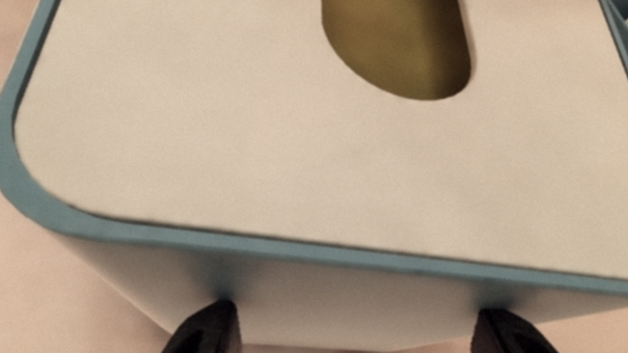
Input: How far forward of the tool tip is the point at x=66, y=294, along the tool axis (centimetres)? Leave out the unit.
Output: 3.8
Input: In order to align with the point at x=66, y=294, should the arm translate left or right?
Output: left
